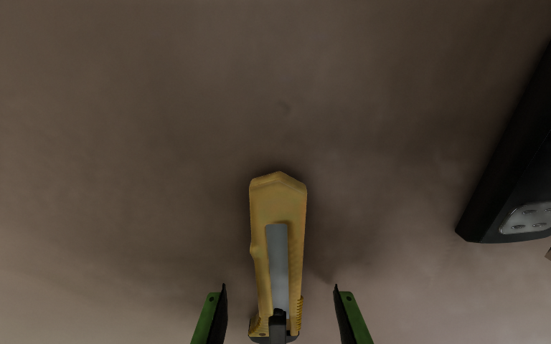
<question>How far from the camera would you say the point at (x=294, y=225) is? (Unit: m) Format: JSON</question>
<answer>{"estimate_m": 0.071}</answer>
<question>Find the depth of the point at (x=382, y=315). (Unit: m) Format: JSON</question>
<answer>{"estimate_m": 0.134}</answer>
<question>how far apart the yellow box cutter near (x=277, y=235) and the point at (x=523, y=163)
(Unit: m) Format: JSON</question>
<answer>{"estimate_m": 0.090}</answer>
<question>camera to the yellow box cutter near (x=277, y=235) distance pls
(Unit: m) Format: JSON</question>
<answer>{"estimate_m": 0.077}</answer>
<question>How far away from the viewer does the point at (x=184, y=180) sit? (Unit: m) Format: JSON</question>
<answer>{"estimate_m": 0.073}</answer>
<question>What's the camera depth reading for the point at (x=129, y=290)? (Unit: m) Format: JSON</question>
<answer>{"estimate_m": 0.115}</answer>
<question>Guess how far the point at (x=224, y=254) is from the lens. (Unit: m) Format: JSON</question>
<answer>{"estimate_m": 0.097}</answer>
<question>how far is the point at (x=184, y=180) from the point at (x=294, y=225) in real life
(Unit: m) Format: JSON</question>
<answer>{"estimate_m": 0.049}</answer>
